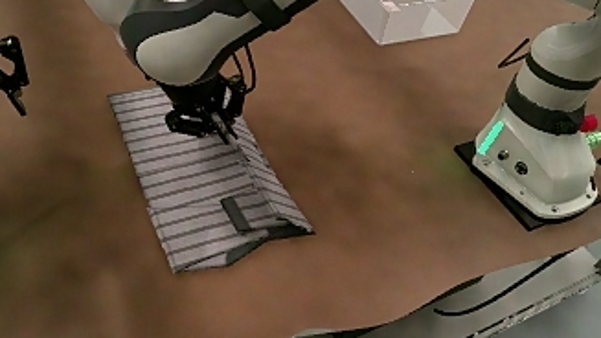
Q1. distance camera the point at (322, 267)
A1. 29.9 inches.

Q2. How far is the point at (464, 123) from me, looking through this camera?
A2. 40.3 inches.

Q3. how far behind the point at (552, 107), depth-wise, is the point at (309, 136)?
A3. 5.7 inches.

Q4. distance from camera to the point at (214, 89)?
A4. 29.4 inches.

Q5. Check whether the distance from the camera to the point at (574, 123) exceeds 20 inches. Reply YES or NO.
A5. YES.

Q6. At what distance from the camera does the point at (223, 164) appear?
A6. 34.5 inches.

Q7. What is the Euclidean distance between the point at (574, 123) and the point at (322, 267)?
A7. 17.6 inches.

